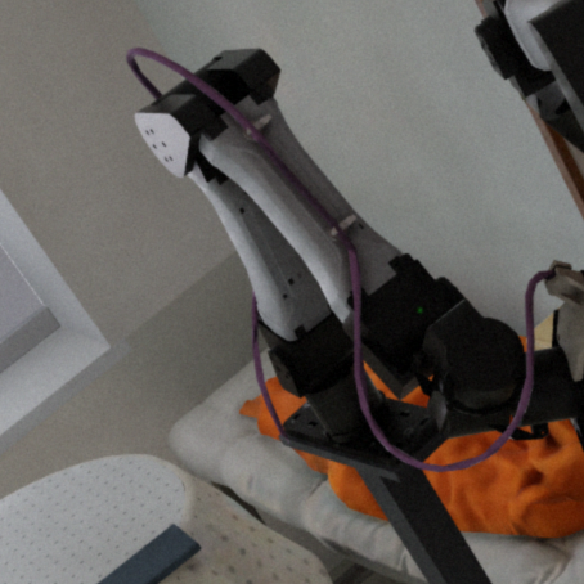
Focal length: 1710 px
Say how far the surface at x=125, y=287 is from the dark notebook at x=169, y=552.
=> My estimate is 1.01 meters.
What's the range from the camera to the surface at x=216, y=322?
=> Depth: 3.25 meters.
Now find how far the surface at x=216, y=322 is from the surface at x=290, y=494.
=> Roughly 0.61 meters in a straight line.
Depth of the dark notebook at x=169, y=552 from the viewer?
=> Somewhere near 2.22 meters.
